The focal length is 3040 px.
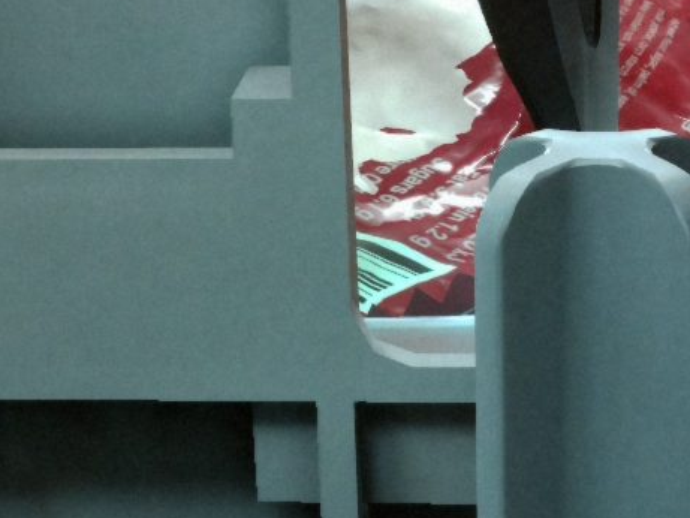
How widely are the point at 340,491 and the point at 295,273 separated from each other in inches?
0.61

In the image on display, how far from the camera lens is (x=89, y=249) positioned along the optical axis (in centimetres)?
19.8

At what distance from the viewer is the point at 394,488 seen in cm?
20.4

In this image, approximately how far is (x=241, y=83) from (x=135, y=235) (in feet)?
0.040

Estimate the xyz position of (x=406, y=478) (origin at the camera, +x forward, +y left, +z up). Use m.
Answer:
(0.204, -0.004, -0.015)

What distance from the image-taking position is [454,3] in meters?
0.437

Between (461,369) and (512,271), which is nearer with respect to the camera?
(512,271)

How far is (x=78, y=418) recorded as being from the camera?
21.2cm

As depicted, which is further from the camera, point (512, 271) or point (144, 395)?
point (144, 395)

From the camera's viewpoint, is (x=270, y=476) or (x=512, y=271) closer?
(x=512, y=271)

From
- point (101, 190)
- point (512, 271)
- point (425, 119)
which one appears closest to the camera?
point (512, 271)

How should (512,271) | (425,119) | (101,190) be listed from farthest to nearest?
(425,119) > (101,190) > (512,271)

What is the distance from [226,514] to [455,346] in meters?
0.111

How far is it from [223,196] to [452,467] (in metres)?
0.025

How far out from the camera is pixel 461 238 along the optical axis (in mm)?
377

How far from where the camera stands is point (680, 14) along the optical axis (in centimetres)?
44.4

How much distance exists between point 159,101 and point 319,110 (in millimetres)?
15

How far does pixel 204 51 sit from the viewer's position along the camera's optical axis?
201 millimetres

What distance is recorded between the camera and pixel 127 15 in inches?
7.92

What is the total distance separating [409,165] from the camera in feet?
1.285

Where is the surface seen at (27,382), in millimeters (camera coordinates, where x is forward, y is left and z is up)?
(202, 21, -8)

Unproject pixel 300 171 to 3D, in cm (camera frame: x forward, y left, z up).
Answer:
(19.5, 0.3, 0.6)
